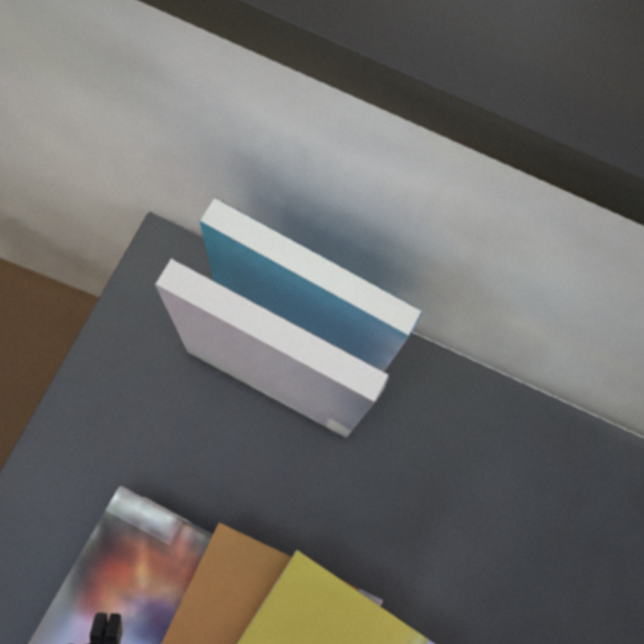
true distance the point at (305,468) to the point at (215,221)	0.285 m
the point at (305,468) distance from lens	0.764 m
far object the point at (175,265) vs the point at (445,565)	the point at (445,565)
the point at (89,387) z distance from camera	0.771 m
